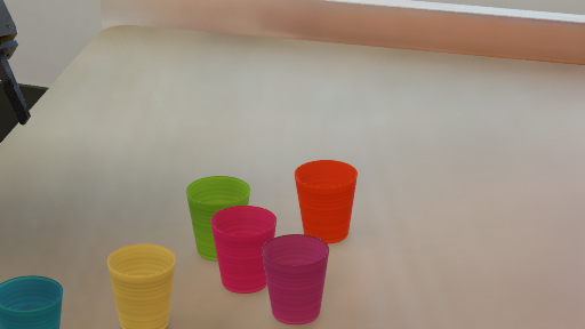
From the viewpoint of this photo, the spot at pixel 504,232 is 2.6 m away.
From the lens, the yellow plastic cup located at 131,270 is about 2.4 m away.
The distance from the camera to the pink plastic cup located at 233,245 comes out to 2.5 m.
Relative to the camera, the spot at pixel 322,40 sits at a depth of 3.2 m.
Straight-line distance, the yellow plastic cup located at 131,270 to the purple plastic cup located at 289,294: 0.2 m.
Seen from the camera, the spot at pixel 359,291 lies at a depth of 2.5 m.
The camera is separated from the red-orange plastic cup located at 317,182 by 2.6 m.
